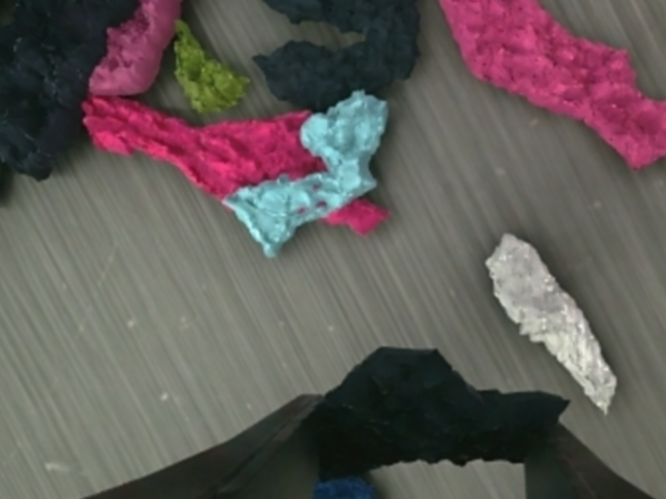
**how far away is point (516,26) from the camera in this shot
Answer in m.**
Point (516,26) appears at a camera distance of 0.240 metres.

**How far back from the lens is the bright pink long paper scrap seen at (484,30)? Answer in m.**
From the lens, the bright pink long paper scrap seen at (484,30) is about 0.242 metres away.

**Which is closer to where the photo was taken from, point (167,290) or the black paper scrap seen at (399,385)?**
Comparing point (167,290) and the black paper scrap seen at (399,385), the smaller distance from the camera belongs to the black paper scrap seen at (399,385).

**Work out how far the magenta paper scrap seen at (270,155) is from the camera's viewpoint. Answer in m.**
The magenta paper scrap seen at (270,155) is at a depth of 0.253 metres.

**How distant is the bright pink long paper scrap seen at (484,30) from the magenta paper scrap seen at (270,155)? Answer in m.**
Straight-line distance, the magenta paper scrap seen at (270,155) to the bright pink long paper scrap seen at (484,30): 0.099 metres.

